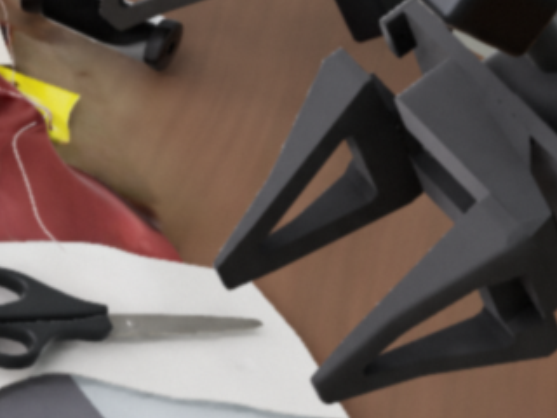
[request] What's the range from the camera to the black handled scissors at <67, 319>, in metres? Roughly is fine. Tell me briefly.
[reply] 1.2 meters.
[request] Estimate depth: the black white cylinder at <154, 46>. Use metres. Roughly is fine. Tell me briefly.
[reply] It's about 1.4 meters away.
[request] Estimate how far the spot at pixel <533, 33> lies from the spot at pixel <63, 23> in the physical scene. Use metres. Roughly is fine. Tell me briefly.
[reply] Estimated: 0.6 meters.
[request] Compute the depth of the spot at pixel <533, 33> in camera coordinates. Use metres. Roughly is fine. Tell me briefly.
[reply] Looks like 0.8 meters.
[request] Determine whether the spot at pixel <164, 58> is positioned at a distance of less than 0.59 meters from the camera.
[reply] No
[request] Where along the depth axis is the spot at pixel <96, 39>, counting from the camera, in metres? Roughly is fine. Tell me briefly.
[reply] 1.4 meters or so.
